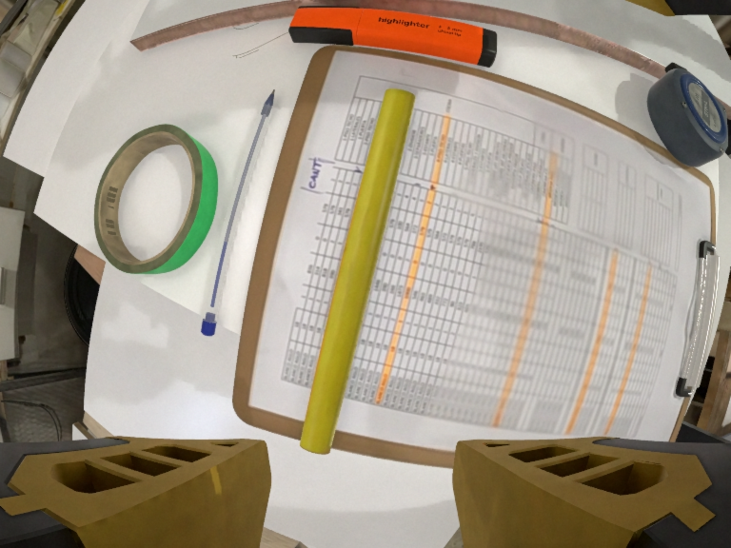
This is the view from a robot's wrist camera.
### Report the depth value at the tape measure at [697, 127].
0.114m.

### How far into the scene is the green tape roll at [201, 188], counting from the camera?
0.150m.

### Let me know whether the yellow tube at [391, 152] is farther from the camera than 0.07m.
Yes.

